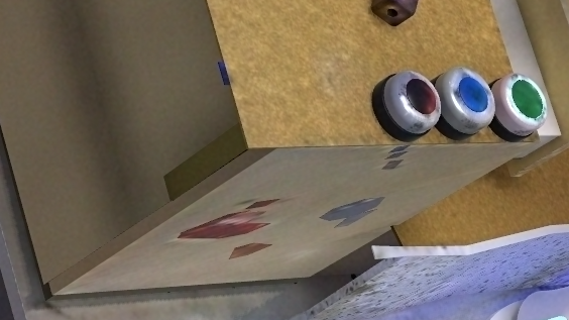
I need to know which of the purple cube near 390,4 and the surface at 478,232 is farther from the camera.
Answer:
the surface at 478,232
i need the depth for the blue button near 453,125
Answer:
2.33 m
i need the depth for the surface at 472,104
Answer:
2.33 m
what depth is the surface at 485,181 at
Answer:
2.73 m
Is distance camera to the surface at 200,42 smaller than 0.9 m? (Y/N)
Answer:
N
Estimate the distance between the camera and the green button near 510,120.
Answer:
2.38 m
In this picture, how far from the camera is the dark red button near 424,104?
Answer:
2.29 m
